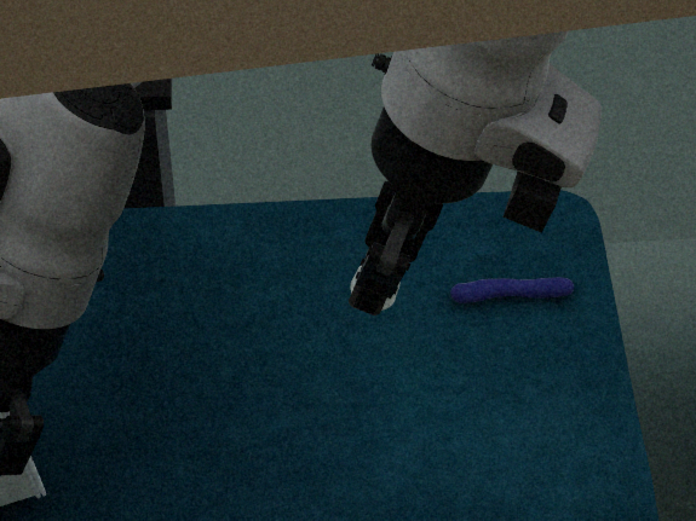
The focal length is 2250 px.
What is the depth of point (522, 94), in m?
1.288
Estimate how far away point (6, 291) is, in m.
1.500
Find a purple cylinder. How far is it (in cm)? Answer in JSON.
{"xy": [546, 285], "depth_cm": 183.0}
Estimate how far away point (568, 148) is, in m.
1.312
